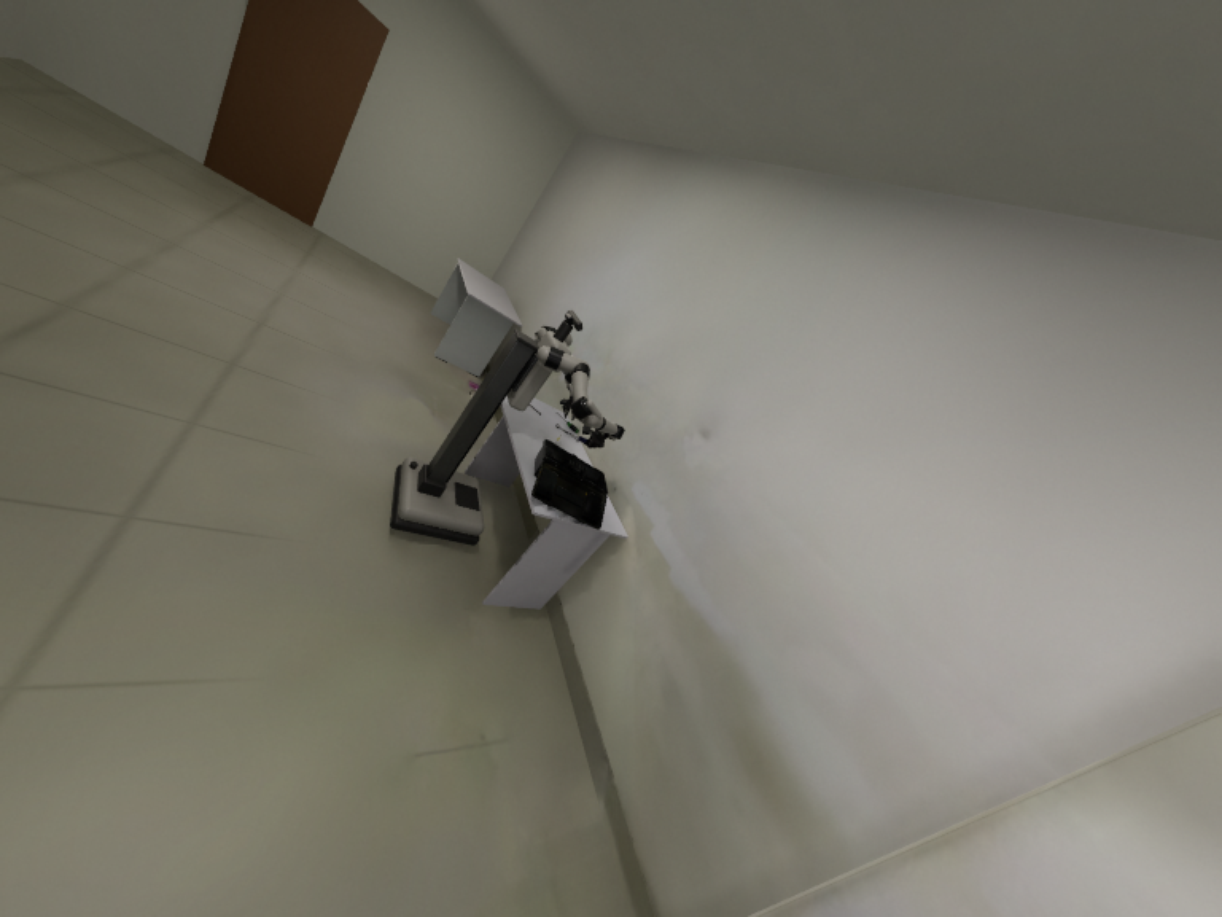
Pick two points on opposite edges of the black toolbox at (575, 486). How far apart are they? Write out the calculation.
Real size ≈ 40.4 cm
Edges: (534, 466), (605, 501)
Size in the image = sqrt((605 - 534)^2 + (501 - 466)^2) = 79 px
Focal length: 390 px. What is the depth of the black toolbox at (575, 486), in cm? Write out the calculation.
Depth = focal length * real size / size in the image = 390 * 40.4 / 79 = 199.4 cm
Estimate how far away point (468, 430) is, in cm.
205.2
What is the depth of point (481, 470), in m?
2.91
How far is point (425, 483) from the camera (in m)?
2.13
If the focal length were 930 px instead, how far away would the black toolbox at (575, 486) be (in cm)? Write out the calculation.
Depth = focal length * real size / size in the image = 930 * 40.4 / 79 = 475.6 cm
